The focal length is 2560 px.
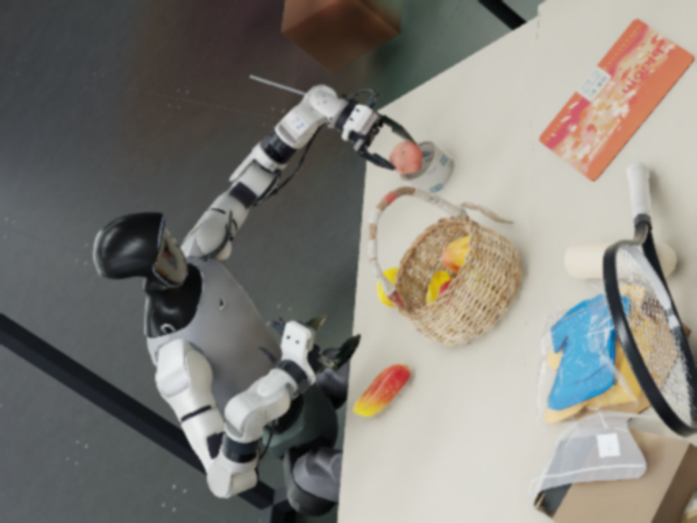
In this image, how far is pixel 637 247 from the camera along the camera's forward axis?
3.97m

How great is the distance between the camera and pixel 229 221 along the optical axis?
14.670 ft

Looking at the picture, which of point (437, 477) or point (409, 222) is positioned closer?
point (437, 477)

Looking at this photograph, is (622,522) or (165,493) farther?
(165,493)

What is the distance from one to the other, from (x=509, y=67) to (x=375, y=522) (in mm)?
903

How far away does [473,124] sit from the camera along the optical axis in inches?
179.34

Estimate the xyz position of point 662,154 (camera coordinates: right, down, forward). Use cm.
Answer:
(50.8, -17.3, 413.3)

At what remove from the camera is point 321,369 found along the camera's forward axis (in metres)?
4.21

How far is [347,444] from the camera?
432.7cm

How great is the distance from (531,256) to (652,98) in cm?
32.9

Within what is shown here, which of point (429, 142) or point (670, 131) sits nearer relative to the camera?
point (670, 131)

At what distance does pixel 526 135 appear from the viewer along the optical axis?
4.42 m

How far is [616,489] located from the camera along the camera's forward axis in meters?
3.74

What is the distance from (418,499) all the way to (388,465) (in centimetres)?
12.1

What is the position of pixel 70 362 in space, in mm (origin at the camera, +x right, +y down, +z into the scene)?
(-573, 209, 5262)

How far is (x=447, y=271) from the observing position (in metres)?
4.35

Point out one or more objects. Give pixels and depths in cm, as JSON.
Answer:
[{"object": "frosted plastic bag", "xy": [572, 461], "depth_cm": 384.0}, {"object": "red printed mouse mat", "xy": [621, 86], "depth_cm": 430.1}, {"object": "wicker basket", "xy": [493, 267], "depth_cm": 427.2}, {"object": "pink peach", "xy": [406, 153], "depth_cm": 448.3}]

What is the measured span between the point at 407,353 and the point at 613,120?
1.721 feet
